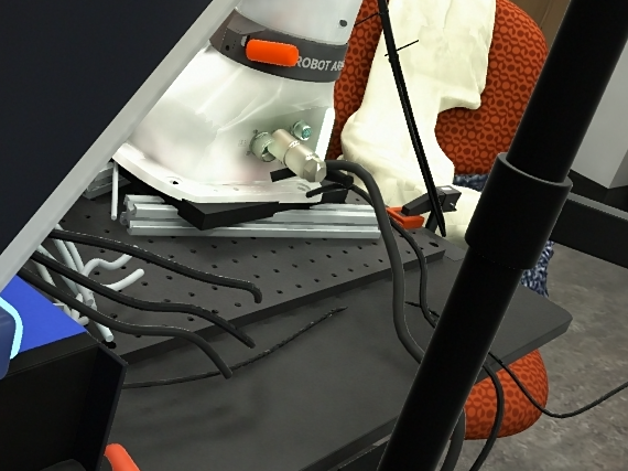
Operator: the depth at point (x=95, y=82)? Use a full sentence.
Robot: Looking through the camera, point (x=95, y=82) is about 36.6 cm away.
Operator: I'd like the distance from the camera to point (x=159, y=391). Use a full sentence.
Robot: Point (x=159, y=391) lies at roughly 56.3 cm from the camera.
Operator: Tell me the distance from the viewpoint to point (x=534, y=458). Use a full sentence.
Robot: In this image, the depth of point (x=534, y=458) is roughly 203.8 cm.
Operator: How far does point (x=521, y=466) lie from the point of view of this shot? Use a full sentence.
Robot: The range from the camera to point (x=521, y=466) is 199.3 cm.
